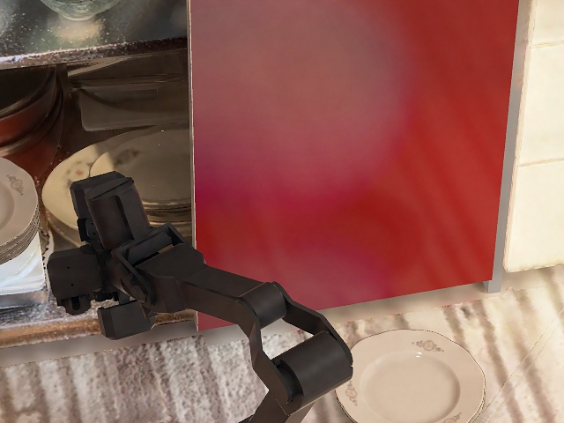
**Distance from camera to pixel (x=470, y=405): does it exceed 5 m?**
no

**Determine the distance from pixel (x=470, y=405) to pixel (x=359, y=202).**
0.28 m

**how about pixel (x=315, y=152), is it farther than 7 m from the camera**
no

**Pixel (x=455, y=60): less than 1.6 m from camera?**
no

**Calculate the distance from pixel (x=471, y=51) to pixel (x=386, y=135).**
0.15 m

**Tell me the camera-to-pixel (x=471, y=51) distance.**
2.80 m

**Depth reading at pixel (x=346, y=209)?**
2.92 m

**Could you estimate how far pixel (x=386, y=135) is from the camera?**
2.86 m

